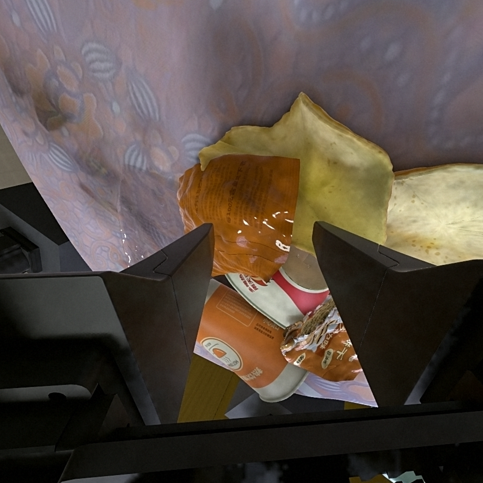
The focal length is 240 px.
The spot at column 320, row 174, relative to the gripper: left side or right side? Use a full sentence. To center on the spot at column 320, row 174, the arm must translate right.
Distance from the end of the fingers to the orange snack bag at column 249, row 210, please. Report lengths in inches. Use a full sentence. The gap from the gripper tips to the orange snack bag at column 249, row 210 is around 0.9 in.
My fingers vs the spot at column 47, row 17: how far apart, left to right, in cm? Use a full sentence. With respect to the gripper tips, the lateral displacement of the spot at column 47, row 17 is 15.8 cm to the left.
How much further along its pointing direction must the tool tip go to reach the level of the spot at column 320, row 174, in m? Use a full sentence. For the fingertips to be even with the spot at column 320, row 174, the arm must advance 0.054 m.
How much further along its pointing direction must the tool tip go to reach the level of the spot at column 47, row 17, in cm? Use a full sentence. The fingertips would come level with the spot at column 47, row 17 after a forward move of 16.2 cm.
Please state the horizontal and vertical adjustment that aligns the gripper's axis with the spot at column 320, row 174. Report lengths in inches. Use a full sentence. The in-plane displacement from the gripper axis to the spot at column 320, row 174 amounts to 1.7 in to the right and 0.5 in up.
